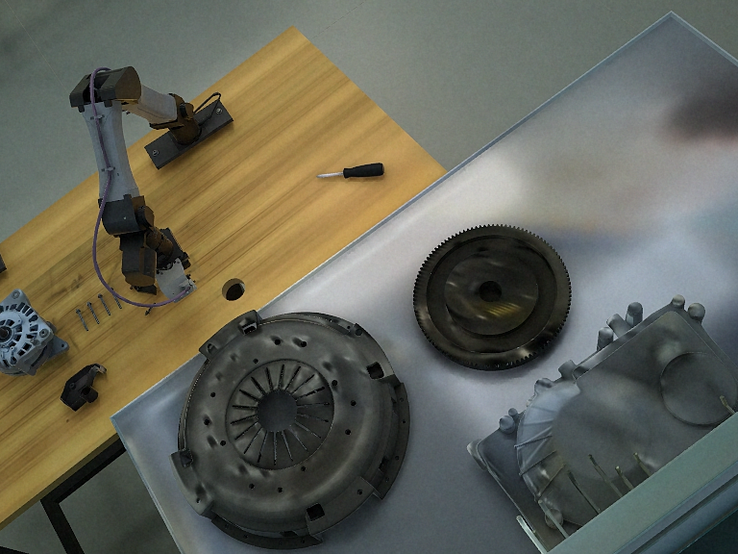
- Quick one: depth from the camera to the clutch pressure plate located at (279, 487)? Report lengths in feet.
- The depth is 4.8 feet.
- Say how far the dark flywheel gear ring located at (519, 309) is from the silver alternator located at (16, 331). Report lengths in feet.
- Roughly 3.3 feet.
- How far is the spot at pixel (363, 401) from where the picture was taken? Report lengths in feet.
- 4.9 feet, roughly.
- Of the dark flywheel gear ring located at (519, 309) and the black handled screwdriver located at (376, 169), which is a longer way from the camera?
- Probably the black handled screwdriver.
